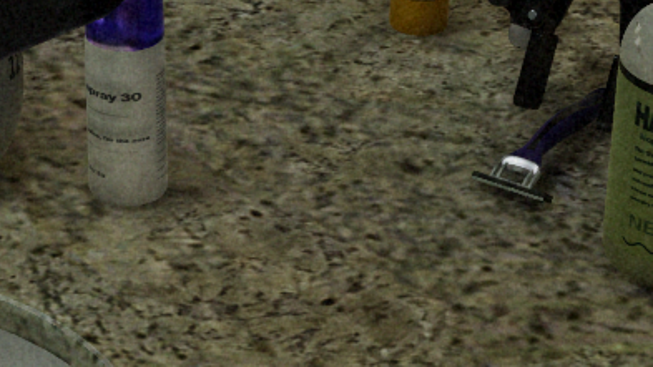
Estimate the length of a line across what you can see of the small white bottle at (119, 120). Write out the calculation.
Actual size: about 3.7 cm
Edges: (86, 121), (165, 120)
Size in the image = sqrt((165 - 86)^2 + (121 - 120)^2) = 79 px
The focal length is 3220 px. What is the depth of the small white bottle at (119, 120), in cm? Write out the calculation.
Distance from the camera = focal length * actual size / size in the image = 3220 * 3.7 / 79 = 150.8 cm
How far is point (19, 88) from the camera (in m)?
1.508
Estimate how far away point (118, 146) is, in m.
1.492
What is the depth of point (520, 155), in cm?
153.2
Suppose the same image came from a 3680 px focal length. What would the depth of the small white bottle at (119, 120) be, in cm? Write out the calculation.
Distance from the camera = focal length * actual size / size in the image = 3680 * 3.7 / 79 = 172.4 cm
